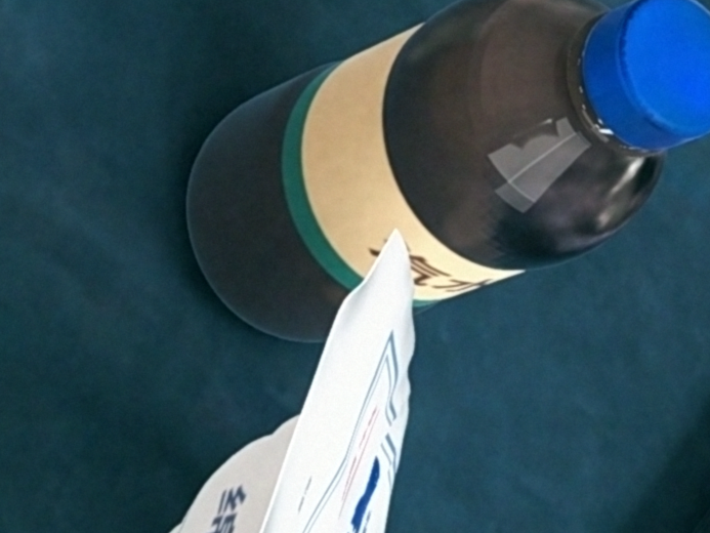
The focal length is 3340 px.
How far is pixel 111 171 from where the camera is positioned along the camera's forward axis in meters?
0.77

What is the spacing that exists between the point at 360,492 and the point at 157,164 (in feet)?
0.50

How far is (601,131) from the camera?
67.0 centimetres

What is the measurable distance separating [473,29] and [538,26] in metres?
0.01

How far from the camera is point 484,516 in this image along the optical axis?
2.642ft

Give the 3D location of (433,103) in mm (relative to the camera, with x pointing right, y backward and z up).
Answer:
(16, -686, 34)

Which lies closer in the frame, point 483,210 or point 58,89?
point 483,210

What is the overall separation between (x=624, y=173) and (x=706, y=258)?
0.591 feet

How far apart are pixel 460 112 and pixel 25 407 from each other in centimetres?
12.9

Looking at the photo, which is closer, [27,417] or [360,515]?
[360,515]

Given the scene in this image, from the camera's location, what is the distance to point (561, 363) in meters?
0.83

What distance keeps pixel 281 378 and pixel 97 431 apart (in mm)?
51

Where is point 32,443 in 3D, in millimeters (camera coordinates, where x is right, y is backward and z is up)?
(-72, -742, -39)

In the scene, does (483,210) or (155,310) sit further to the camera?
(155,310)

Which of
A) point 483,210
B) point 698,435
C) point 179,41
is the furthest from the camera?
point 698,435

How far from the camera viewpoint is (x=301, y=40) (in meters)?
0.81

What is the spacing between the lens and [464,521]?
802mm

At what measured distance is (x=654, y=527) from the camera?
2.732 feet

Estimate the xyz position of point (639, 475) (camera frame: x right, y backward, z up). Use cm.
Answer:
(7.1, -83.4, -5.2)

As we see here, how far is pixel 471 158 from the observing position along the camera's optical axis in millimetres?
682

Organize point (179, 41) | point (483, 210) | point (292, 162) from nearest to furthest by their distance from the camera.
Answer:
point (483, 210) → point (292, 162) → point (179, 41)

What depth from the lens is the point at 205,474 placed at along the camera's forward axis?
30.12 inches

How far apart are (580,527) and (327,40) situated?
13.5 cm
